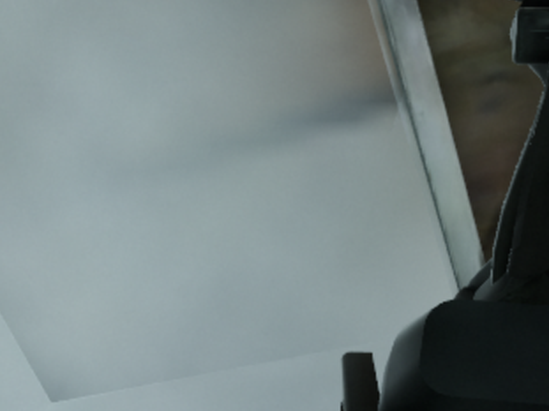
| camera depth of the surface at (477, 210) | 0.938 m |
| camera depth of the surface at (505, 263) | 0.447 m |
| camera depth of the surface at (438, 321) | 0.122 m |
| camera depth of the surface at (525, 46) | 0.388 m |
